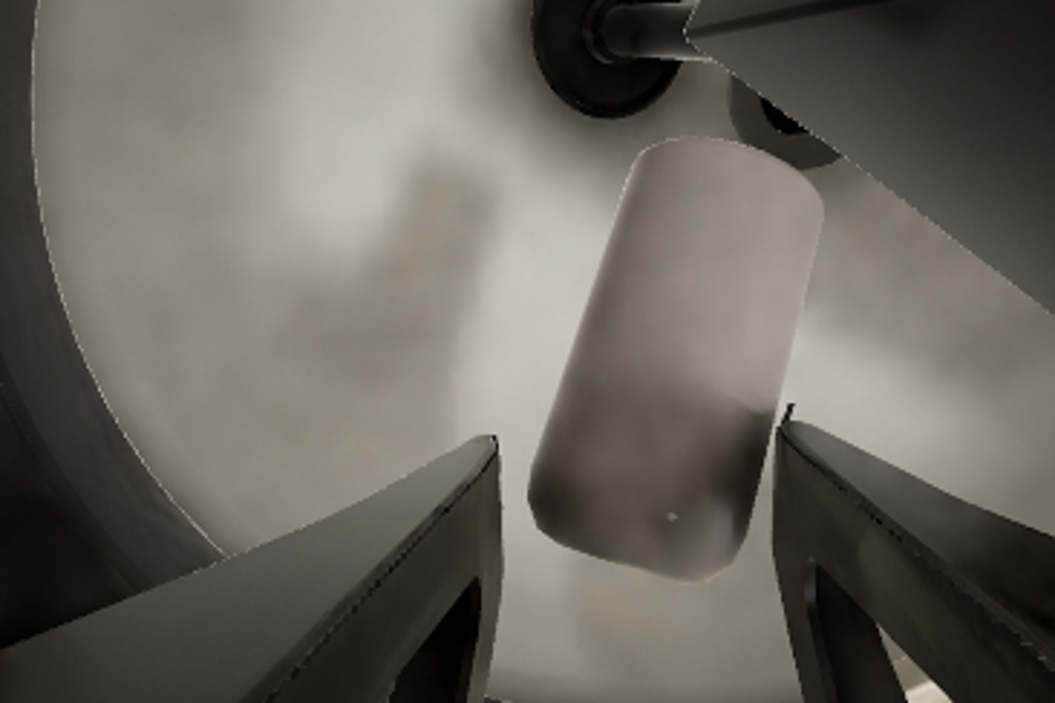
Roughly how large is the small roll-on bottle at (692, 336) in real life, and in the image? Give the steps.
Real size ≈ 5.3 cm
Edges: (617, 564), (755, 149)
Apparent size = √((755 - 617)² + (564 - 149)²) = 437 px
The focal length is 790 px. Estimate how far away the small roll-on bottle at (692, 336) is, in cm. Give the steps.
Distance from the camera = focal length × real size / apparent size = 790 × 5.3 / 437 = 9.6 cm
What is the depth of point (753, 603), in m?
0.189
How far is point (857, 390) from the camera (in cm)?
24.0
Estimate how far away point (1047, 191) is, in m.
0.106
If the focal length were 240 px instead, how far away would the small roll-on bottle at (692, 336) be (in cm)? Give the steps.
Distance from the camera = focal length × real size / apparent size = 240 × 5.3 / 437 = 2.9 cm
